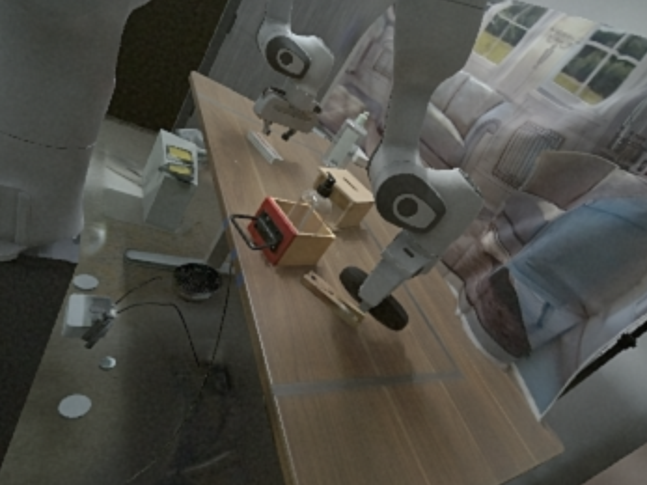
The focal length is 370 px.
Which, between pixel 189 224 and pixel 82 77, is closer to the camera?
pixel 82 77

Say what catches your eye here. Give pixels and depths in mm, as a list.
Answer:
- floor fan (194,275): 1833 mm
- large clear pump bottle (357,135): 1363 mm
- red fronted drawer (289,247): 764 mm

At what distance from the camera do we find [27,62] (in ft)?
1.41

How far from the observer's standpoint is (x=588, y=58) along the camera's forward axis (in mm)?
883

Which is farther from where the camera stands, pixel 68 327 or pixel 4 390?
pixel 68 327

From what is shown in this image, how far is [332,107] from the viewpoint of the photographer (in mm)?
1914

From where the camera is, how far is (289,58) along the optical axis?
1.00 metres

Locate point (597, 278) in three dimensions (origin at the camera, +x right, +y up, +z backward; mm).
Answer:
(676, -90, -767)

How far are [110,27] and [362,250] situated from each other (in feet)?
2.45

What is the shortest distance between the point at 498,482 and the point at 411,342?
31.9 centimetres

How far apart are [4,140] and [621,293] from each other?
3.566ft

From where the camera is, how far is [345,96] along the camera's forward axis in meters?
1.85

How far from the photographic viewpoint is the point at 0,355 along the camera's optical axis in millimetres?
648

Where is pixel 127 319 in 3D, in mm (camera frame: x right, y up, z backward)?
(-699, -306, -1604)

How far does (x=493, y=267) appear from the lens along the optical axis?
3.396ft

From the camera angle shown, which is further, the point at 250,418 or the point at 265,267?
the point at 250,418

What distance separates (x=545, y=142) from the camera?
905 mm

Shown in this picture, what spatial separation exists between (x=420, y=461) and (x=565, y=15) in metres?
1.23
